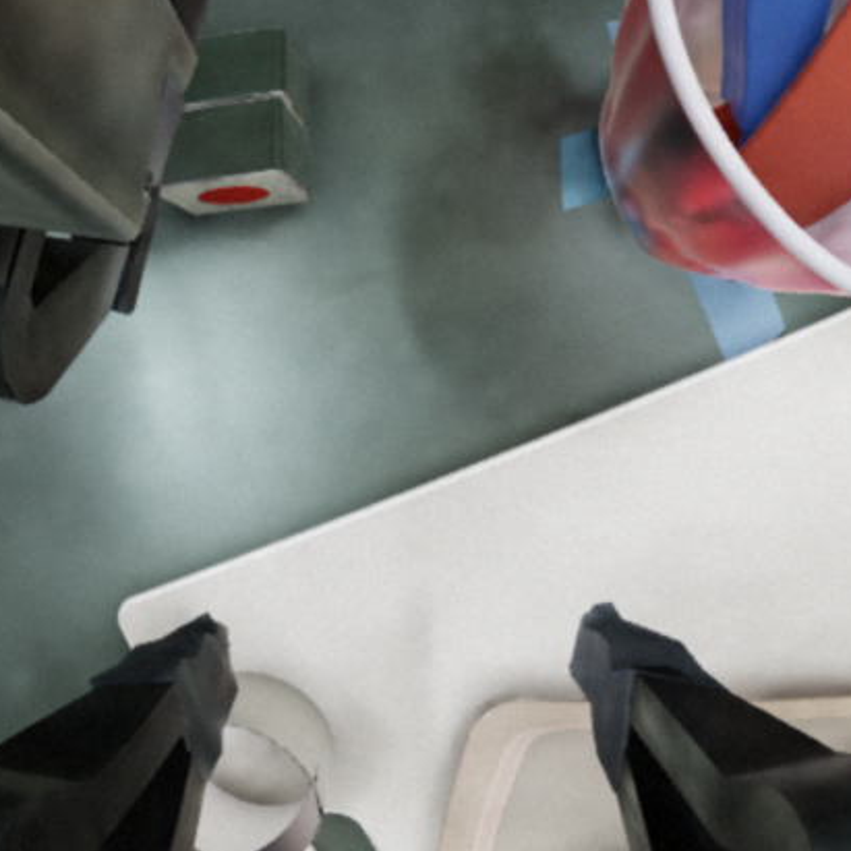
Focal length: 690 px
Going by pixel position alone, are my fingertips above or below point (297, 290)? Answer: Below.
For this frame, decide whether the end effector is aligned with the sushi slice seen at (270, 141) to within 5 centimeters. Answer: No.
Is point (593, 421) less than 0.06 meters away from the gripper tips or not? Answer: No.
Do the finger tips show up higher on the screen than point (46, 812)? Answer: Yes.
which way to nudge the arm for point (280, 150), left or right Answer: Left.
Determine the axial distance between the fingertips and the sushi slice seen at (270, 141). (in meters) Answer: Roughly 0.063 meters.
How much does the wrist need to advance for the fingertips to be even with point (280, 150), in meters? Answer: Roughly 0.063 meters.
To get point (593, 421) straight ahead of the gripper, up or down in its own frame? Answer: Up.
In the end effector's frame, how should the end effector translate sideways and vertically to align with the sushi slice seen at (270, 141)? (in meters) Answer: Left: 0.034 meters, then up: 0.096 meters.
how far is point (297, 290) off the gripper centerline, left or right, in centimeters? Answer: Left: 3.4 centimeters.
